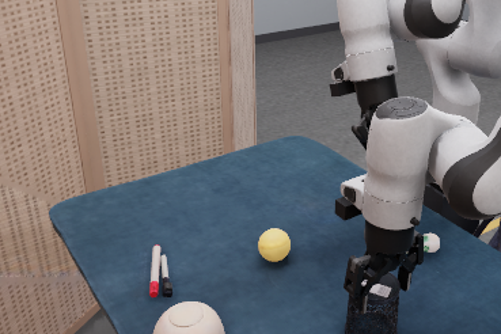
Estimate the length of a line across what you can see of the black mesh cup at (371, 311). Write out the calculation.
Physical size ≈ 8.0 cm
Edges: (347, 310), (397, 313)
Size in the image = √((397 - 347)² + (313 - 310)²) = 50 px
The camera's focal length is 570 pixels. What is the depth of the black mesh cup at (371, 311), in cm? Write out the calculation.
Depth = focal length · physical size / size in the image = 570 · 8.0 / 50 = 91.2 cm
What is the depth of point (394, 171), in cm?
77.3
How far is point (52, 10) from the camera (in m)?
1.52
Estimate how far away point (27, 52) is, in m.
1.47
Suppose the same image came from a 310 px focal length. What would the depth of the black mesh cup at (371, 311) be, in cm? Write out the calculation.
Depth = focal length · physical size / size in the image = 310 · 8.0 / 50 = 49.6 cm
